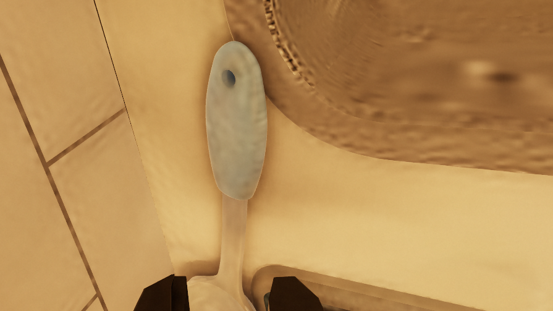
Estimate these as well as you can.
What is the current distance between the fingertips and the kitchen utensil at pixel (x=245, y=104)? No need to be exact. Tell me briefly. From the fingertips, the distance to the kitchen utensil at pixel (x=245, y=104) comes to 5 cm.
